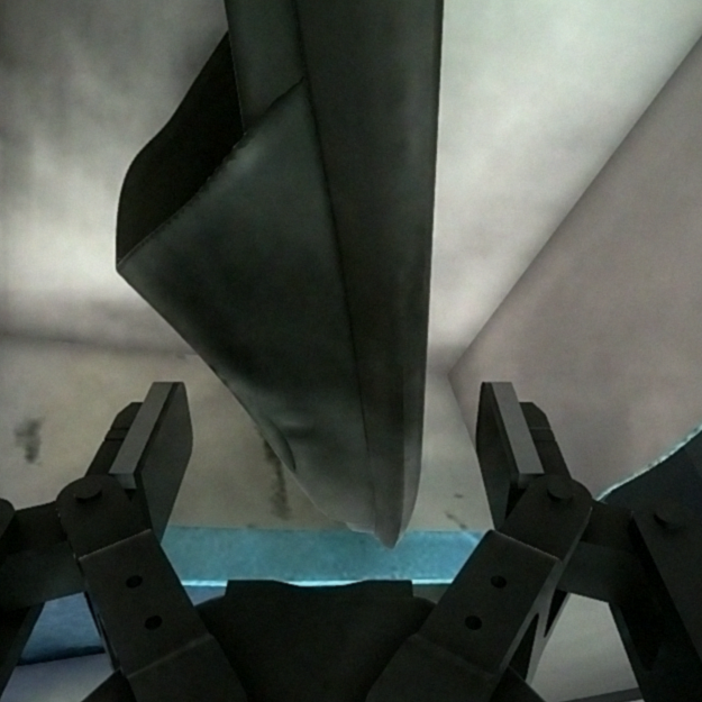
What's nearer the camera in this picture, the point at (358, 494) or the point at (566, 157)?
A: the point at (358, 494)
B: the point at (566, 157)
A

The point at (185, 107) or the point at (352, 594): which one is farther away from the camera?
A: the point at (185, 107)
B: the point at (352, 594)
A

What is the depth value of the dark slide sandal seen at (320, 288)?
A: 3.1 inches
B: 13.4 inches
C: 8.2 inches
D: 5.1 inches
D

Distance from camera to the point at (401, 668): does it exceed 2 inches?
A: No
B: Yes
B

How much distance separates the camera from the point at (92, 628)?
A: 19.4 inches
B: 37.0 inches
A

